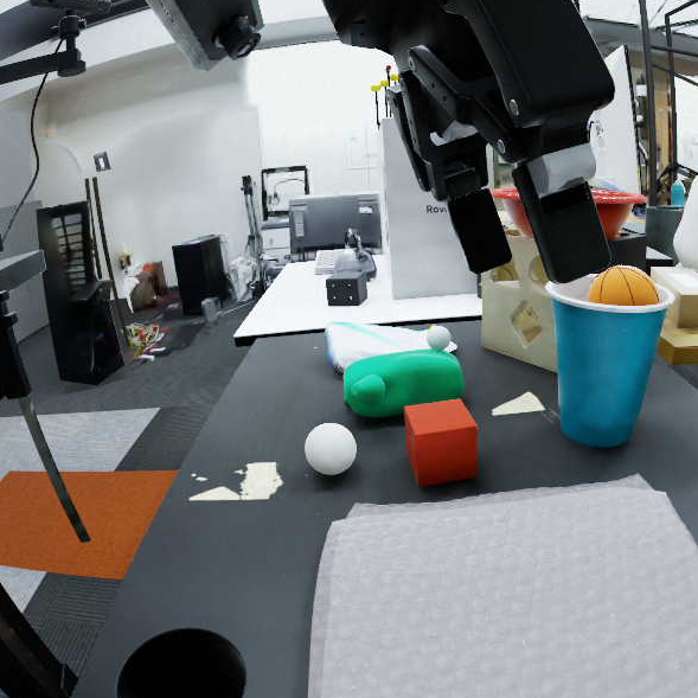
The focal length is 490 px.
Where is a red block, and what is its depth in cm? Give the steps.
Pixel: (441, 450)
Edge pixels: (436, 401), (448, 482)
Size in pixels = sqrt((448 - 436)^2 + (482 - 401)^2) = 82 px
True size ≈ 6.0 cm
Depth = focal length * true size / size in pixels = 490 * 6.0 / 82 = 35.9 cm
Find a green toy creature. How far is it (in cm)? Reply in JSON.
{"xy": [378, 384], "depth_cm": 40.5}
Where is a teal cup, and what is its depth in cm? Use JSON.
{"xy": [614, 377], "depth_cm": 34.2}
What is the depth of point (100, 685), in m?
0.180
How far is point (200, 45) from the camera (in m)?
0.171
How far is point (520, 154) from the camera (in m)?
0.127
